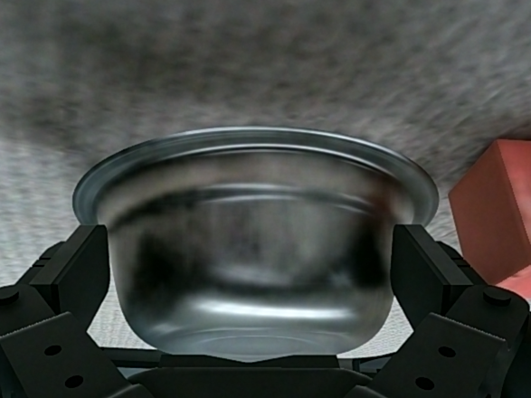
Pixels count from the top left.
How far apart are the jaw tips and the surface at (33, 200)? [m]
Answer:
Roughly 0.078 m.
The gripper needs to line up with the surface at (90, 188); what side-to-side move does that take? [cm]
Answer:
Roughly 5.2 cm left.
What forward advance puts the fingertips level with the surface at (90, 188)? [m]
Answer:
0.010 m along the approach axis.
